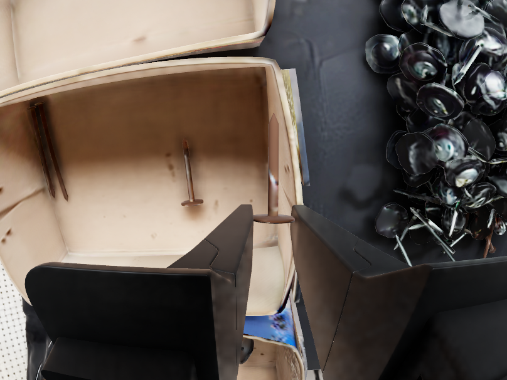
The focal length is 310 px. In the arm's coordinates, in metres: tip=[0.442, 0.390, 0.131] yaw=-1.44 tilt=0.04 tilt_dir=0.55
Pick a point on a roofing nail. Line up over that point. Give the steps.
Roofing nail: at (484, 106)
Where the gripper would land: (258, 151)
Error right in the image ≈ 0.129 m
Error up in the image ≈ 0.048 m
Image right, in the arm's axes = (cos(yaw), sin(yaw)) = (cos(-1.44), sin(-1.44)) = (0.130, -0.991)
Image up, in the arm's axes = (-sin(yaw), cos(yaw)) = (0.991, 0.130)
Move = error right × image right + error up × image up = 0.129 × (0.130, -0.991) + 0.048 × (0.991, 0.130) = (0.064, -0.122) m
Target = tip + move = (0.442, 0.390) + (0.064, -0.122) = (0.506, 0.268) m
Distance to move = √(0.064² + (-0.122)²) = 0.138 m
Lined up to begin with (within 0.02 m)? 0.138 ≥ 0.02, so no
